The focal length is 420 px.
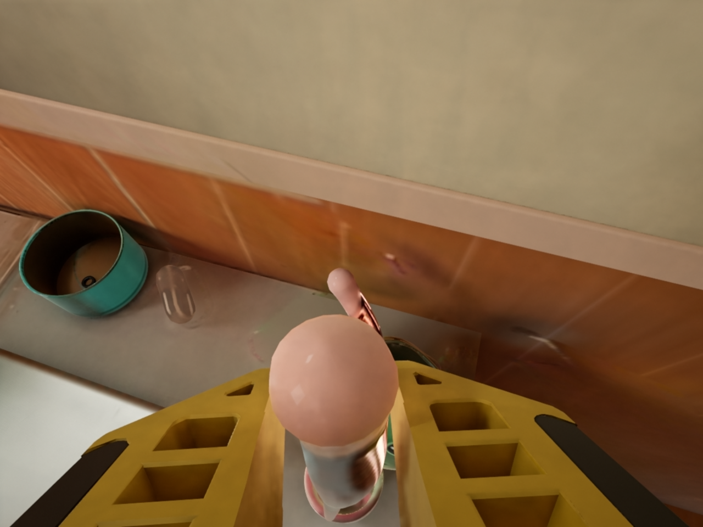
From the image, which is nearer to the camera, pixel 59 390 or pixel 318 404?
pixel 318 404

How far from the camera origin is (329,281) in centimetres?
23.5

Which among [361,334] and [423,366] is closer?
[361,334]

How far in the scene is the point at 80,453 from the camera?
28.3 centimetres

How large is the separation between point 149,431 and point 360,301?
178mm

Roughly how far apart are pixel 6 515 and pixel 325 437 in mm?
327

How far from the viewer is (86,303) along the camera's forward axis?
32.5cm

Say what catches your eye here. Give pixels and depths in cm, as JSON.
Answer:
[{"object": "teal tin can", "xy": [56, 274], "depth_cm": 36.3}, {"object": "makeup brush", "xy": [357, 370], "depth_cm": 6.1}]

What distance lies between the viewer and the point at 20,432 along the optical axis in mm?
289

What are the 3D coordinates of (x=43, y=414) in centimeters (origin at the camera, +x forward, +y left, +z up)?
(29.4, 21.7, -10.6)

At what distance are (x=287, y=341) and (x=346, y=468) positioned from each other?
0.028 metres

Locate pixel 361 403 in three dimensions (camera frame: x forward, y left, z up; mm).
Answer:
(61, -1, -20)

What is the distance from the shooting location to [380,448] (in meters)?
0.080

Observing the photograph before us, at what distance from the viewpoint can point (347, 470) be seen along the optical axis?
7.7 cm

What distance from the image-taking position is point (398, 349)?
10.92 inches

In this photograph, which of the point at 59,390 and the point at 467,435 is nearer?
the point at 467,435

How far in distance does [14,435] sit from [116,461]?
31.7cm

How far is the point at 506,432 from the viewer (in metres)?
0.062
